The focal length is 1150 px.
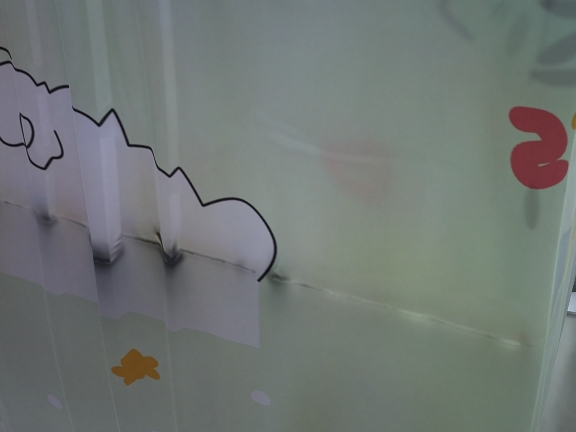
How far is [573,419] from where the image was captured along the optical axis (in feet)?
7.10

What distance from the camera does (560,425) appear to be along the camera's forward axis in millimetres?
2155

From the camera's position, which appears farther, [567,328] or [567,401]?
[567,328]

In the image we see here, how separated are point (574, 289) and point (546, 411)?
32.3cm

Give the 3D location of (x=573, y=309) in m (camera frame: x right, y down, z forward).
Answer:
(0.587, 0.192, 2.360)

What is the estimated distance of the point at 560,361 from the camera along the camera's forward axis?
2272mm

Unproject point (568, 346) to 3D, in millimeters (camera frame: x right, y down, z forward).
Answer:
(562, 262, 2301)

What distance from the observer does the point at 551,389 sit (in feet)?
7.29

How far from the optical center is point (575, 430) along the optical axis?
214.7 cm

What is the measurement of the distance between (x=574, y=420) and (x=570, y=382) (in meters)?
0.09

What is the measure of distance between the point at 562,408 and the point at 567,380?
2.79 inches

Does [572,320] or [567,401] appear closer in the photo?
[567,401]

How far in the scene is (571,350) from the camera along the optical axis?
7.522ft

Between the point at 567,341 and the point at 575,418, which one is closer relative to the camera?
the point at 575,418

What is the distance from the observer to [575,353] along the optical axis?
2.29 meters

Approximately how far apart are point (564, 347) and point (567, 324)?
0.208ft

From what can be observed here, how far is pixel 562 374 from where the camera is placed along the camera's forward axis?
224.7 centimetres

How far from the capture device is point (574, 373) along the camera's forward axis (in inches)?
88.53

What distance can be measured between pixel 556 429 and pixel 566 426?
0.02m

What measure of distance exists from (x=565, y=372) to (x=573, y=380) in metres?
0.02

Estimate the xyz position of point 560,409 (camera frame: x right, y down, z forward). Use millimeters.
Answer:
(519, 368, 2184)
